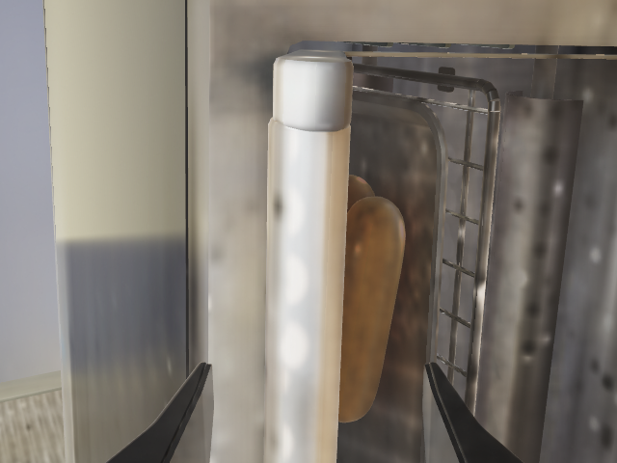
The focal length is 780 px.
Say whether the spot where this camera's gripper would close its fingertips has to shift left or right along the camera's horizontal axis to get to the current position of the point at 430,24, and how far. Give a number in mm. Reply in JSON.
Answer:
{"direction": "right", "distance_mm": 34}

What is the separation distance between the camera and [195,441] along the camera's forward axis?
156mm

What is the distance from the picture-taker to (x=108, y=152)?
0.319 metres

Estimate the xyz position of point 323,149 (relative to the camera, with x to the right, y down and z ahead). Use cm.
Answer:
(0.3, -1.9, 18.1)

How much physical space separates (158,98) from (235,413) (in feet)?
0.331

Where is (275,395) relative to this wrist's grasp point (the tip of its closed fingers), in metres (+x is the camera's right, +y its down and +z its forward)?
(-0.011, 0.007, 0.024)

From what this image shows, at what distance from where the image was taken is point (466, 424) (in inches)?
5.78

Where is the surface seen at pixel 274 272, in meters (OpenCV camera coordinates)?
(-0.008, 0.010, 0.192)

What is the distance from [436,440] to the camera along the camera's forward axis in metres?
0.157

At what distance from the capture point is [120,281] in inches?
12.62

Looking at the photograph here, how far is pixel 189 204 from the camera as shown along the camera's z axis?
233 millimetres

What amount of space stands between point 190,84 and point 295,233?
0.208ft

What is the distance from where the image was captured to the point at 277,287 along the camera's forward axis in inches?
7.58

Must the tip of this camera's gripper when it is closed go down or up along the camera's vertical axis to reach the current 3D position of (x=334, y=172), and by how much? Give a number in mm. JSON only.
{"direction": "up", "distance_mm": 49}

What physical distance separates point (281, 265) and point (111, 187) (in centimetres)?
15.1

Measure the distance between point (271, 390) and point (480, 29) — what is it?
0.404ft

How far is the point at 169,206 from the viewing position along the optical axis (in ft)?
0.818

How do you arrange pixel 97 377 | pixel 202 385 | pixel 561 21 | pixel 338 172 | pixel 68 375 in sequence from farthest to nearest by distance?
1. pixel 68 375
2. pixel 97 377
3. pixel 561 21
4. pixel 338 172
5. pixel 202 385

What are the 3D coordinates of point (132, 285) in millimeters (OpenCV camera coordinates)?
(-67, 21, 302)

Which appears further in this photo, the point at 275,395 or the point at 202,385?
the point at 275,395

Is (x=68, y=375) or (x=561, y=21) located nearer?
(x=561, y=21)

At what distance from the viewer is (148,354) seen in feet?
0.947

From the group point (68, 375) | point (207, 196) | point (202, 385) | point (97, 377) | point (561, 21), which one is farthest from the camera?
point (68, 375)

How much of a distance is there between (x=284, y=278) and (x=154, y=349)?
0.107 m

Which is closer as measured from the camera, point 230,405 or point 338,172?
point 338,172

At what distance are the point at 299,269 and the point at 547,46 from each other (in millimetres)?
183

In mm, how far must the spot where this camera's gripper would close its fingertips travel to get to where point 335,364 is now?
24
